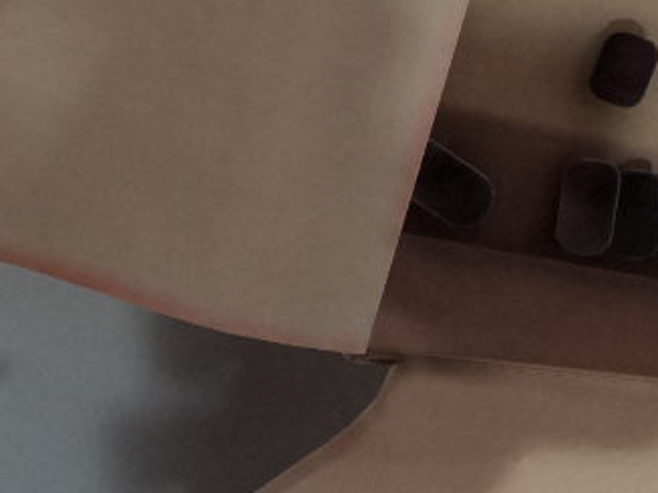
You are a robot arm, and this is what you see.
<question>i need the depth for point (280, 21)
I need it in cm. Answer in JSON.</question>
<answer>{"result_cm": 20.5}</answer>
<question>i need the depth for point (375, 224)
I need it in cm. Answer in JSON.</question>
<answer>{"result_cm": 22.3}</answer>
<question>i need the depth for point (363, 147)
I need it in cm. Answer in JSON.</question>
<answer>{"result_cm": 21.7}</answer>
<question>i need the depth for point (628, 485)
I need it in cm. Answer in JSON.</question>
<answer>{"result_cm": 30.6}</answer>
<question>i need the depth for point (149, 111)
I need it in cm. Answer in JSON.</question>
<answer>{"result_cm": 20.9}</answer>
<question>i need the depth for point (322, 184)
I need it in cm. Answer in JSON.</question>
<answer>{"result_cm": 21.8}</answer>
